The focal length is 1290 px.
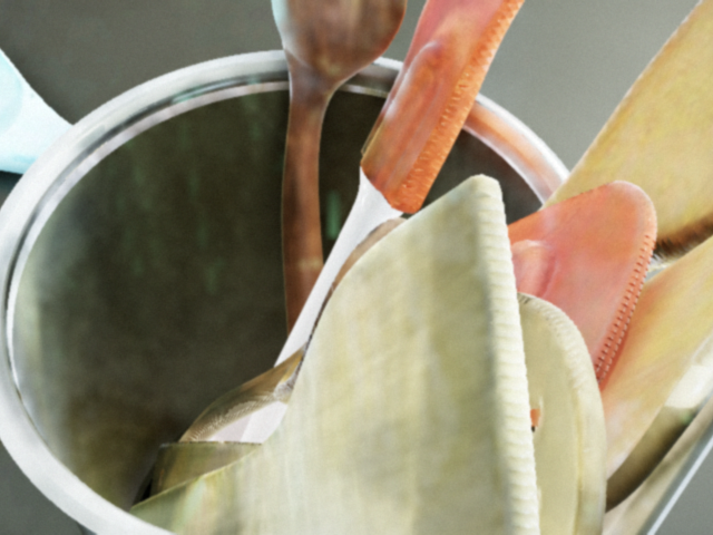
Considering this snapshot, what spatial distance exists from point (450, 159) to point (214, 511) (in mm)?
111

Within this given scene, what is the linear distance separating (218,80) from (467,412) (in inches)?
7.66

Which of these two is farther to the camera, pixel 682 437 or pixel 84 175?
pixel 84 175

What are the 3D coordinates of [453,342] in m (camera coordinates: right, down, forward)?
(0.012, 0.009, 0.160)

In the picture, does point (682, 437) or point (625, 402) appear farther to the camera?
point (625, 402)

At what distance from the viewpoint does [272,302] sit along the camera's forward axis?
415mm

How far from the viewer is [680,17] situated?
568 mm

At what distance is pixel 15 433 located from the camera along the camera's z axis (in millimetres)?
272

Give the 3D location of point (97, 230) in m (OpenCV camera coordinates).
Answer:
(-0.069, -0.010, 0.340)

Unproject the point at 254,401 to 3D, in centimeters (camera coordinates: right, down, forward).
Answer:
(-2.6, 3.5, 33.3)

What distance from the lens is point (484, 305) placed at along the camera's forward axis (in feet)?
0.495

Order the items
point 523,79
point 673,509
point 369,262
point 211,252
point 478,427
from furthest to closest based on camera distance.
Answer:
point 523,79 → point 673,509 → point 211,252 → point 369,262 → point 478,427

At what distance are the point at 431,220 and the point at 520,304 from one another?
2.4cm

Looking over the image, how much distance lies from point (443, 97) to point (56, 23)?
0.320 m

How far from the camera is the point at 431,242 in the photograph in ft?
0.547

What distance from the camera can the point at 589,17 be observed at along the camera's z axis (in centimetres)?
56.9

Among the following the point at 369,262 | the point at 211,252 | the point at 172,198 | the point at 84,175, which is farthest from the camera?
the point at 211,252

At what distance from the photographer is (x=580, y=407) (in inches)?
6.21

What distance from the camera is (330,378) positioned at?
0.694ft

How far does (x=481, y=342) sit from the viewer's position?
0.152 meters

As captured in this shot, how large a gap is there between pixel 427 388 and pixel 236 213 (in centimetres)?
21.3

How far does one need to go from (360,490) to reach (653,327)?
2.20 inches

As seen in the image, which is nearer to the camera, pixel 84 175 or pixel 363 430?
pixel 363 430
